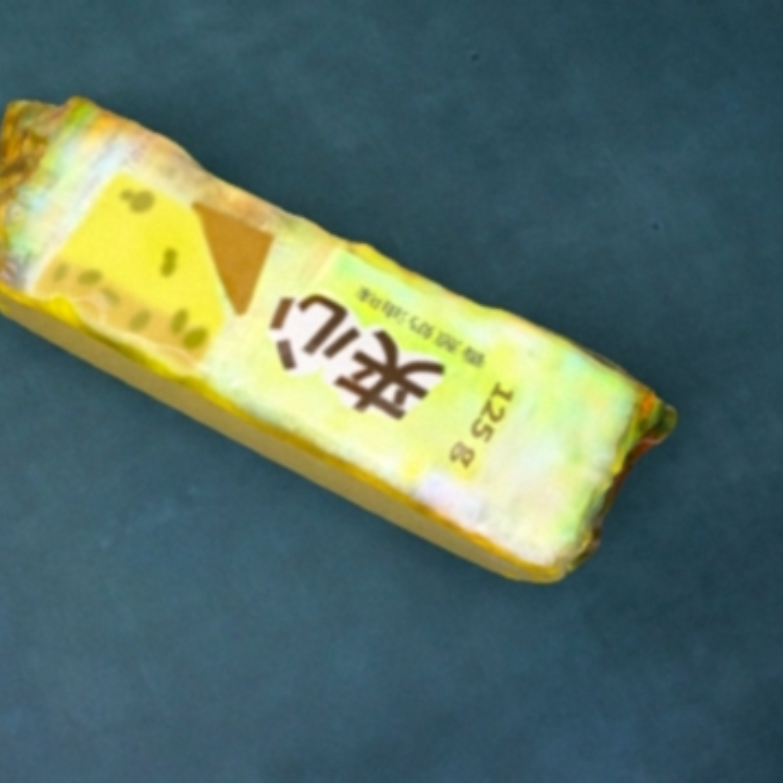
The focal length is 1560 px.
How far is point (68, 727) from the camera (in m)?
0.45
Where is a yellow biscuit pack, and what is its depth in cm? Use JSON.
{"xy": [292, 318], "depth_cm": 41.6}
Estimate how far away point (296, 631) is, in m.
0.45
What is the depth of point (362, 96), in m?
0.49
